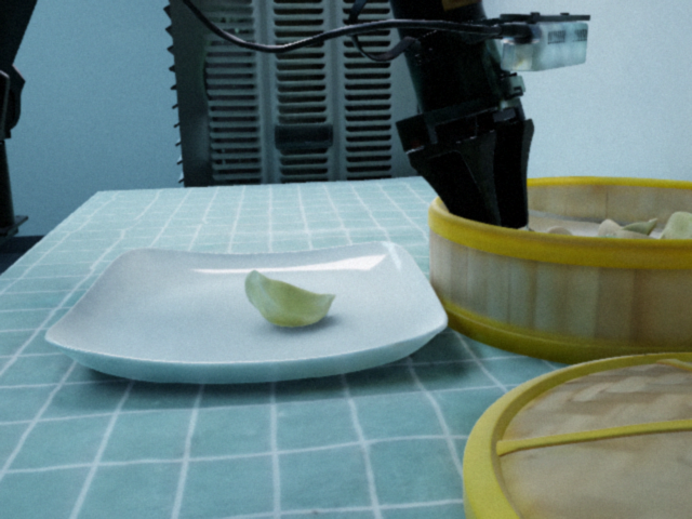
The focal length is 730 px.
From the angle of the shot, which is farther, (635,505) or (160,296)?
(160,296)

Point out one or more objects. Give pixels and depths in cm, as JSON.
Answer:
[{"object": "green dumpling", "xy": [306, 308], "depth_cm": 46.4}, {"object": "white square plate", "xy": [387, 303], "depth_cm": 51.7}]

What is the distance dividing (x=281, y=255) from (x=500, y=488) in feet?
1.203

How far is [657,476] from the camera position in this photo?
25.4 cm

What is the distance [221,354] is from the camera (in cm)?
43.0

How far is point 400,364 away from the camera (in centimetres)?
42.6

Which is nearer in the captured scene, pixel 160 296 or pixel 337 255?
pixel 160 296

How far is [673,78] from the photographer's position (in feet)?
2.172

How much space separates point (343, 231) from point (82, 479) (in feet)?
1.578

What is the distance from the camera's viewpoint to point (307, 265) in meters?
0.599

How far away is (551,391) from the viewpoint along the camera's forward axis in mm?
349

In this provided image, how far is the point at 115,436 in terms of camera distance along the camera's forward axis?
0.343 meters

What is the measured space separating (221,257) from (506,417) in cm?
33.5

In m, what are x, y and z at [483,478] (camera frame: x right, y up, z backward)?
(0.052, -0.082, -0.274)

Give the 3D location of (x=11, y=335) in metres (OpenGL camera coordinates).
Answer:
(-0.220, -0.050, -0.483)

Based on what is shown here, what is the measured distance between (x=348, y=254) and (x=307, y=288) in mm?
60

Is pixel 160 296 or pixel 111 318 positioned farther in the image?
pixel 160 296

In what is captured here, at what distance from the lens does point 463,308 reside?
0.470m
